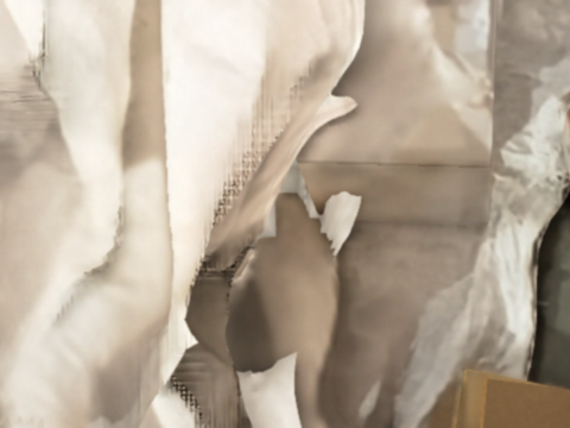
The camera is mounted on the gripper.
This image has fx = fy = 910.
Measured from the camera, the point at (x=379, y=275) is 67.1 centimetres away.
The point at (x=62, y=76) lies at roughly 53.1 centimetres from the camera.
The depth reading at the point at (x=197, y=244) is 52.4 centimetres.
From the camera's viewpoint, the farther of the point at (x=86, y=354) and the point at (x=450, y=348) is the point at (x=450, y=348).
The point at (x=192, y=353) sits 60.1 centimetres from the camera.
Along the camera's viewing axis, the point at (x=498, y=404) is 60.2 centimetres out.
